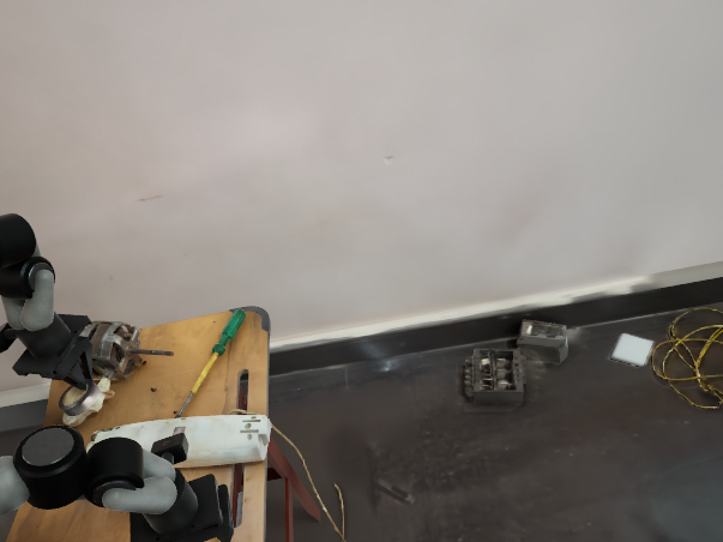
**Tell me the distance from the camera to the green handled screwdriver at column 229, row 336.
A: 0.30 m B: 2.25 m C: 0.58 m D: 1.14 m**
D

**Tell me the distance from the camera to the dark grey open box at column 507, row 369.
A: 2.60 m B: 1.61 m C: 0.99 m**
B

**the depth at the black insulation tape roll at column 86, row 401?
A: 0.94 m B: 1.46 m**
A

